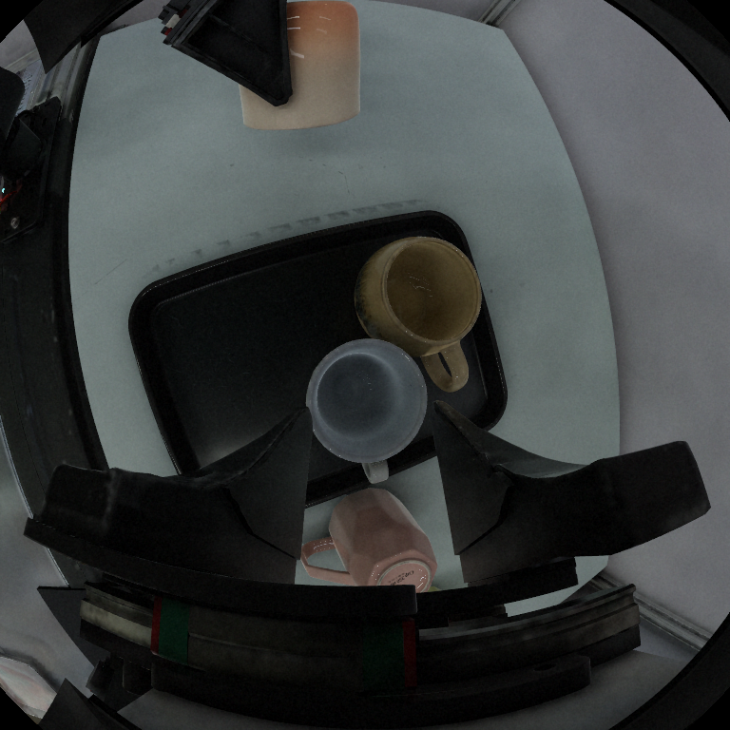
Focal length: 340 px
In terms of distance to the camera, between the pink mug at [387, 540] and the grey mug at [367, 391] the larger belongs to the grey mug.
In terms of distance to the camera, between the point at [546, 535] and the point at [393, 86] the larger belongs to the point at [393, 86].
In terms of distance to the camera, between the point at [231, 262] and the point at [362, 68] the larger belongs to the point at [362, 68].
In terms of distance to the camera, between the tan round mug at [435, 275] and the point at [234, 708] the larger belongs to the tan round mug at [435, 275].
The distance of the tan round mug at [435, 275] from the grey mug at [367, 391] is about 13.1 cm.
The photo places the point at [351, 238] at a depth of 30.9 cm.
